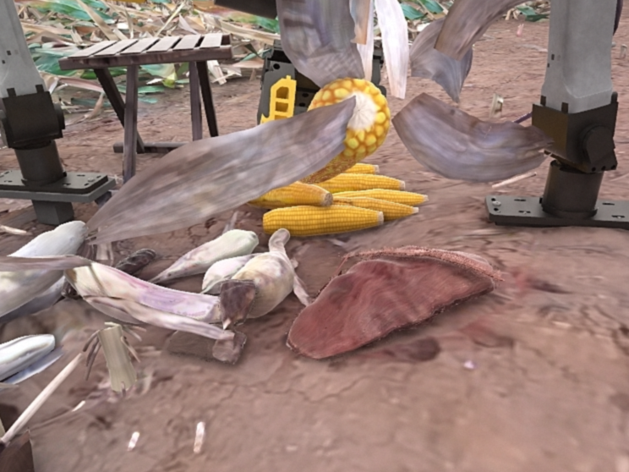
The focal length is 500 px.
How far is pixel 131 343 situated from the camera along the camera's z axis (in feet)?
1.737

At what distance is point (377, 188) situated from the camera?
857 millimetres

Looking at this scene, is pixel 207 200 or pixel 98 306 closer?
pixel 207 200

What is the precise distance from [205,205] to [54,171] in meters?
0.636

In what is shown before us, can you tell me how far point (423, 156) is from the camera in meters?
0.367

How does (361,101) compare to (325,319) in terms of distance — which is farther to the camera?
(325,319)

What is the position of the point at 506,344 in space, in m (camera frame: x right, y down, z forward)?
(0.169, 0.096, 0.439)

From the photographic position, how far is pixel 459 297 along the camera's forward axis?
1.551 feet

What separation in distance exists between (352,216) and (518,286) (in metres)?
0.305

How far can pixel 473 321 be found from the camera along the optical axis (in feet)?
1.539

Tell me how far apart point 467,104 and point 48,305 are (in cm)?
127.1

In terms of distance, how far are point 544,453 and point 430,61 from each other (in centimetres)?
29.0

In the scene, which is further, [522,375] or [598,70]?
[598,70]

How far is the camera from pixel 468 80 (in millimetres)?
1817

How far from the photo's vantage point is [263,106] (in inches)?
16.30

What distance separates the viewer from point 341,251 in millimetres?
743

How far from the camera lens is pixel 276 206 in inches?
33.20

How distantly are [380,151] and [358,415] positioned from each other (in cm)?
85.4

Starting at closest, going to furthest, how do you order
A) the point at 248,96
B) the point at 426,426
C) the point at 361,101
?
the point at 361,101
the point at 426,426
the point at 248,96

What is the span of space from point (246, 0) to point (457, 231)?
401 millimetres

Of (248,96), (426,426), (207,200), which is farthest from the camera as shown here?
(248,96)

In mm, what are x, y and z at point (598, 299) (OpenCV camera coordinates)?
(276, 63, 493)

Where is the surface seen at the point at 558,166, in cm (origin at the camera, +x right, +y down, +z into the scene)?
(30.4, -8.6, 64.0)
